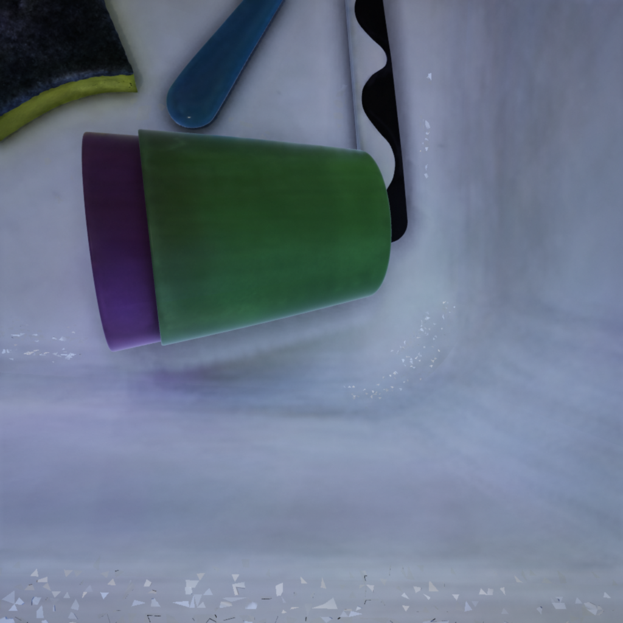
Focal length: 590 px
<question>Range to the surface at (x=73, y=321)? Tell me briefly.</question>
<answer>Approximately 24.4 centimeters.</answer>
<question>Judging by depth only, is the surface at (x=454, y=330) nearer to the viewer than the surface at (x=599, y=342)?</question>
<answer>No</answer>
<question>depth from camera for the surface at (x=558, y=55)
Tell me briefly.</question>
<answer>Maybe 21.4 centimeters.</answer>
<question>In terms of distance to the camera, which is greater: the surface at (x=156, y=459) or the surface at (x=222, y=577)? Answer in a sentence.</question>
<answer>The surface at (x=156, y=459) is the farther one.</answer>
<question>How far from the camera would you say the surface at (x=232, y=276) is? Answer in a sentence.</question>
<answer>I'd say 18.9 centimeters.</answer>
